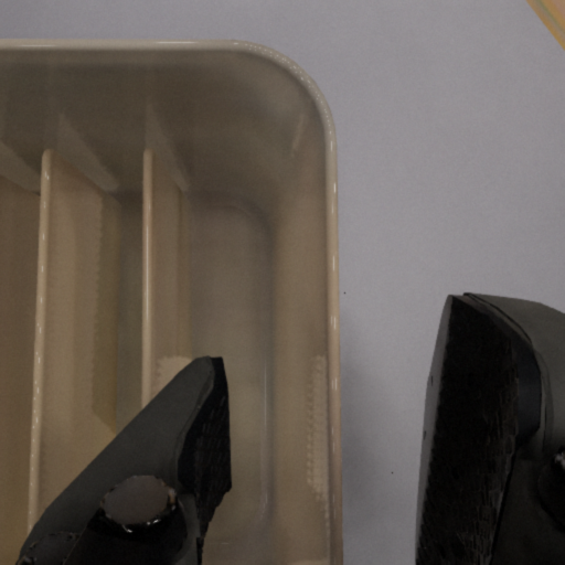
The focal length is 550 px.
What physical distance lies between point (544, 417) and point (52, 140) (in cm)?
13.8

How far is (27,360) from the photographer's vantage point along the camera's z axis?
17.7cm

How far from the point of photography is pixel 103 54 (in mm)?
108

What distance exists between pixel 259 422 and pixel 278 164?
9.2cm

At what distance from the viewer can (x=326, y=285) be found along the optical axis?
0.10 metres

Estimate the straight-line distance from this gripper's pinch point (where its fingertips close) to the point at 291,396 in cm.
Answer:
3.5

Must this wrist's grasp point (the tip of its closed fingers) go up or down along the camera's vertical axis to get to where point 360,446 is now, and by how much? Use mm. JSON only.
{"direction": "down", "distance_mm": 39}

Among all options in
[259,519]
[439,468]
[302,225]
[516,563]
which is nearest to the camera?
[516,563]

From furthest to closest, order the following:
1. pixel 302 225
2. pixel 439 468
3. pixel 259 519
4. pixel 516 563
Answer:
pixel 259 519 → pixel 302 225 → pixel 439 468 → pixel 516 563

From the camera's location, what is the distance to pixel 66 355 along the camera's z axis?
0.481 feet

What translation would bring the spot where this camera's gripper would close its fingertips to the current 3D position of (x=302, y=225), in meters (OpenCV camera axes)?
(-0.004, -0.033, 0.017)

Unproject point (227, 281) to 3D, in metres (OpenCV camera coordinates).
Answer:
(-0.019, 0.000, 0.197)

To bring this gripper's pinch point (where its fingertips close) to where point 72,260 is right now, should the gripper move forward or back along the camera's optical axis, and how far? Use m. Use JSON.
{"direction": "forward", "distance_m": 0.036}

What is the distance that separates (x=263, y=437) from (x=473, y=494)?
0.377 feet

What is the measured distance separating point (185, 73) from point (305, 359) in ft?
0.22

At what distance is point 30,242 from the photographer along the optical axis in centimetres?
17.9

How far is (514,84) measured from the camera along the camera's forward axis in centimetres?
20.7

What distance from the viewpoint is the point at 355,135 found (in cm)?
20.5

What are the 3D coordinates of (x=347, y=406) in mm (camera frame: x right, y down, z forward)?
(23, 44, 196)

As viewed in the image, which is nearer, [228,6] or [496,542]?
[496,542]

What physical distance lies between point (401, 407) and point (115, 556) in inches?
6.18

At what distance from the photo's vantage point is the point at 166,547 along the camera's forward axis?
5.6 centimetres

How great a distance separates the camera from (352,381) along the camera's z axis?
0.647ft

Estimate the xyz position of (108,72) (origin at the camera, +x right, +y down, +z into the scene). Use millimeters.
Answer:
(-36, -44, 115)

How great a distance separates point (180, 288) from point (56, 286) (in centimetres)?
4.2

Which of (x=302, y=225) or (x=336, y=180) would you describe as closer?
(x=336, y=180)

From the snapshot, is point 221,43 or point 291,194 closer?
point 221,43
